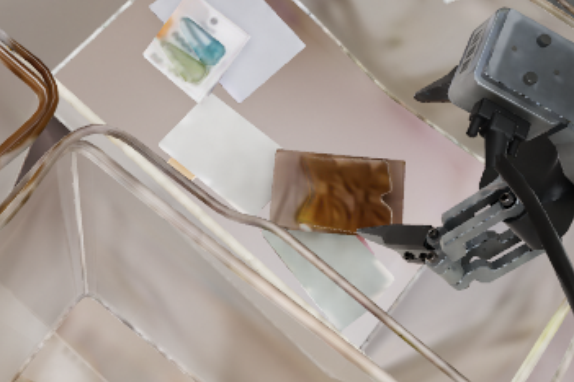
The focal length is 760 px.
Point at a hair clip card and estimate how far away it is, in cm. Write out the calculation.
Location: (195, 53)
Edge pixels: (165, 24), (227, 71)
Span in pixels = √((227 - 165)² + (71 - 24)²) = 78 px
Physical span ≈ 6.0 cm
Distance = focal length × physical span / span in pixels = 760 × 6.0 / 78 = 58.5 cm
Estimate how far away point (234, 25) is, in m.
0.589
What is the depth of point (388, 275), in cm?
54.7
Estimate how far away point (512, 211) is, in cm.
33.2
